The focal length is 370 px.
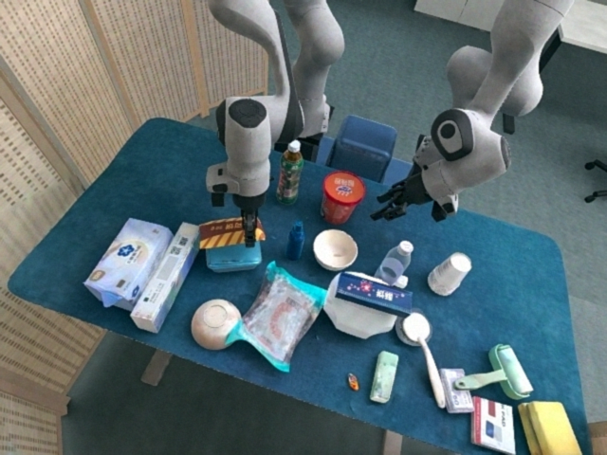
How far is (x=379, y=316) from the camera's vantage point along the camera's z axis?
0.826 m

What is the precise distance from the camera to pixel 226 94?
243.1 cm

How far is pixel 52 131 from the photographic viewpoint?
4.604ft

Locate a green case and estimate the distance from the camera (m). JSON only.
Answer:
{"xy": [378, 390], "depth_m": 0.802}

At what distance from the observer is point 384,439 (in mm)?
1471

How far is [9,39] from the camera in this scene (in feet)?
3.765

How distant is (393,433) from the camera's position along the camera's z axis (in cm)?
148.1

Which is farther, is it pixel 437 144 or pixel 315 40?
pixel 315 40

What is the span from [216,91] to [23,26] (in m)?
1.247

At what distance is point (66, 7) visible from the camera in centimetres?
135.7

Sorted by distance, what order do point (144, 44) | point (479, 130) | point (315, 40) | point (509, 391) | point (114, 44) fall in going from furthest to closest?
point (144, 44)
point (114, 44)
point (315, 40)
point (509, 391)
point (479, 130)

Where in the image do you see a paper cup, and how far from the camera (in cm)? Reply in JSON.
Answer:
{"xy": [447, 276], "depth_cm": 93.9}

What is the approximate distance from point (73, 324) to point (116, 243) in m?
0.644

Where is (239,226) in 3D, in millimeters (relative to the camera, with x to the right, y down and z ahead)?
(-155, -3, 894)

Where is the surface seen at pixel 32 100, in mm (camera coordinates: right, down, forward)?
(-943, -444, 1286)

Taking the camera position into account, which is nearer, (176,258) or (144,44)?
(176,258)

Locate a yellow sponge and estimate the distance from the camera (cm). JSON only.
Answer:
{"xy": [544, 423], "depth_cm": 77.6}

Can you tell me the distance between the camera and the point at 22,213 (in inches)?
35.24

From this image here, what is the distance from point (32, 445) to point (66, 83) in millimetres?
1264

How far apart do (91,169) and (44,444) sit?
1104 mm
